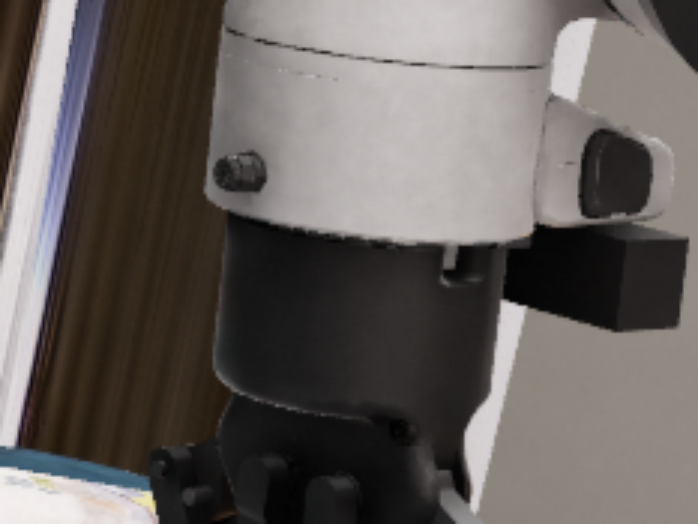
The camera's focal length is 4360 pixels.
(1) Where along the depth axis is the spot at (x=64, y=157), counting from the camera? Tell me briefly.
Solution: Depth: 8.5 feet.
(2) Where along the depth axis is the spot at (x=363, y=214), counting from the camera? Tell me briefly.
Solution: Depth: 3.7 feet.
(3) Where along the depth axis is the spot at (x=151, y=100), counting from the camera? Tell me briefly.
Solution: Depth: 8.7 feet.
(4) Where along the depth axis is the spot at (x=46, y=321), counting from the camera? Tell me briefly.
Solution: Depth: 8.5 feet.
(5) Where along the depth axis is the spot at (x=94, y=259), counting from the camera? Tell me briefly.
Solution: Depth: 8.6 feet.
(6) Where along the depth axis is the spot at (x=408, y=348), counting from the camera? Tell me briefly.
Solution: Depth: 3.7 feet.
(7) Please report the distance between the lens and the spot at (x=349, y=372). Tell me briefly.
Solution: Looks like 3.7 feet.
